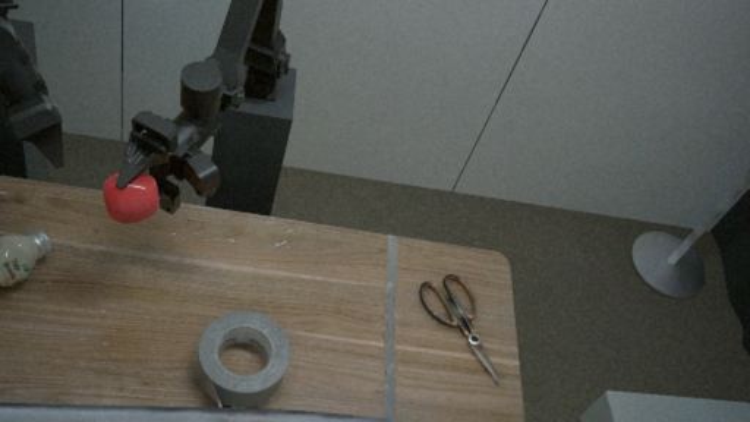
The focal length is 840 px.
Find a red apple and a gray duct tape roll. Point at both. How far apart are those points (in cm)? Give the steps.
Red apple: at (141, 191), depth ≈ 114.0 cm
Gray duct tape roll: at (217, 383), depth ≈ 118.6 cm
Difference in the image plane ≈ 28.4 cm
Depth difference = 118.6 - 114.0 = 4.6 cm
Straight-line distance = sqrt(difference in the image plane^2 + depth difference^2) = sqrt(28.4^2 + 4.6^2) = 28.8 cm
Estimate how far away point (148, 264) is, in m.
1.332
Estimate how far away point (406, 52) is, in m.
2.286
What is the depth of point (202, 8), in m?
2.168
